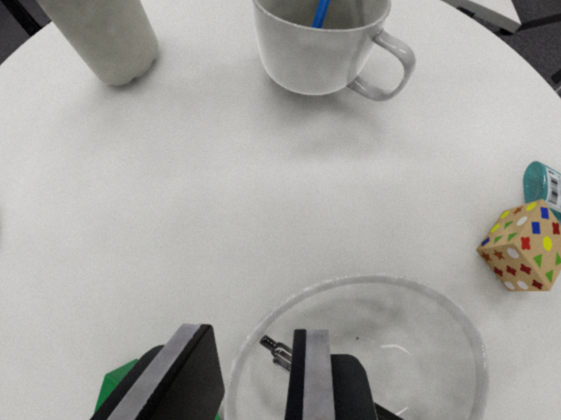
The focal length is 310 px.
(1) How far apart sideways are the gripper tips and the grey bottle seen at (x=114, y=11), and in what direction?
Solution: left 13.7cm
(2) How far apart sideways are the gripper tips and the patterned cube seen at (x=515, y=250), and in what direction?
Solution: right 16.0cm
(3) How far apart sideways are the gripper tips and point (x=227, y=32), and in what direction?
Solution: left 7.7cm
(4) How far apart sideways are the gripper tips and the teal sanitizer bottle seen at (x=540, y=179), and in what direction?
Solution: right 22.0cm
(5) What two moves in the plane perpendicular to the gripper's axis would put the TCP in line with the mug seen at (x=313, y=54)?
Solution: right 1.0cm, up 12.0cm
